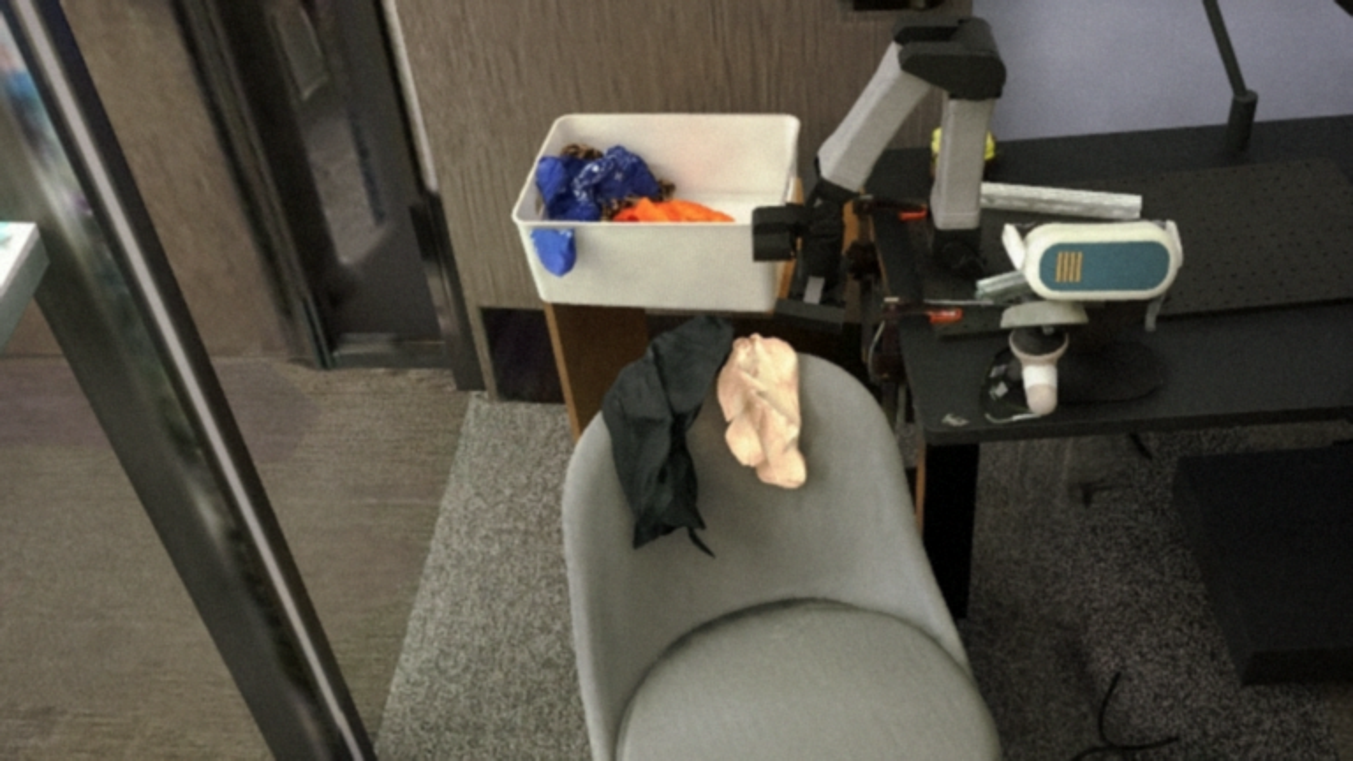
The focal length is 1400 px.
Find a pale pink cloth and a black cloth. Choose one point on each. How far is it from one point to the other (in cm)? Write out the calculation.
Pale pink cloth: at (768, 407), depth: about 170.9 cm
Black cloth: at (631, 414), depth: about 168.6 cm
Difference in the image plane: about 16.7 cm
Depth difference = 170.9 - 168.6 = 2.3 cm
Total distance = sqrt(difference in the image plane^2 + depth difference^2) = sqrt(16.7^2 + 2.3^2) = 16.9 cm
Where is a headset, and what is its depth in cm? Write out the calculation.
Pixel: (1073, 261)
Opposite edges: (1011, 258), (1182, 258)
Apparent span = 1182 - 1011 = 171 px
True span: about 18.5 cm
Depth = focal length * true span / apparent span = 1400 * 18.5 / 171 = 151.5 cm
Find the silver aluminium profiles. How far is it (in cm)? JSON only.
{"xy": [1005, 196], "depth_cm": 194.5}
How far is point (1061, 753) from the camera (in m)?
2.23
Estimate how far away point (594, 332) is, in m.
2.33
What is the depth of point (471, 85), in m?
2.40
